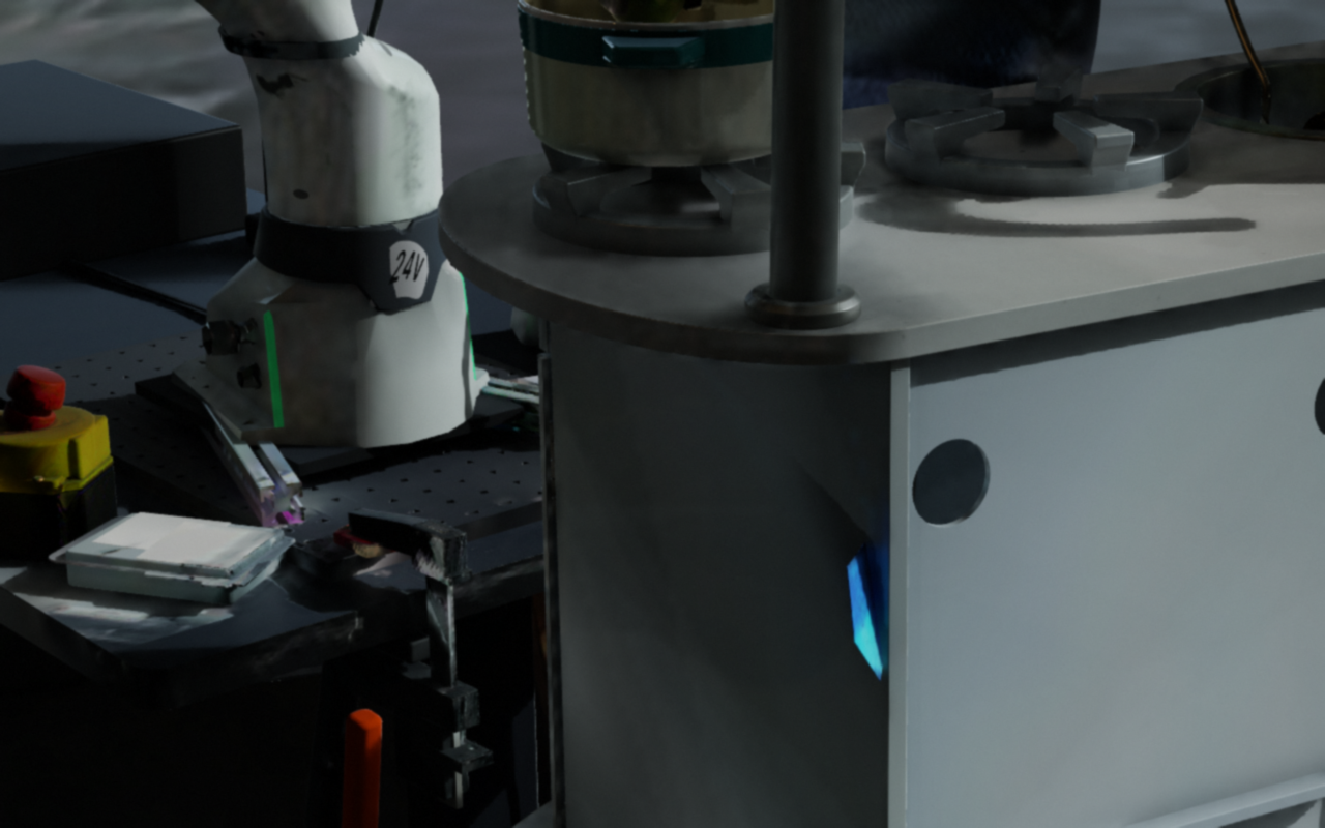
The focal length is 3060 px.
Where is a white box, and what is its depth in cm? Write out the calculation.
Pixel: (215, 558)
Edge pixels: (68, 543), (277, 569)
Span in the image = √((277 − 68)² + (569 − 543)²) = 211 px
Actual span ≈ 12.7 cm
Depth = focal length × actual span / span in the image = 3060 × 12.7 / 211 = 184.2 cm
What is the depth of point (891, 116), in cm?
140.1
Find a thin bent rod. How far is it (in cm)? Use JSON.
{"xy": [1232, 5], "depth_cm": 147.7}
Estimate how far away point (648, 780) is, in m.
1.344
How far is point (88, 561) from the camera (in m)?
1.788
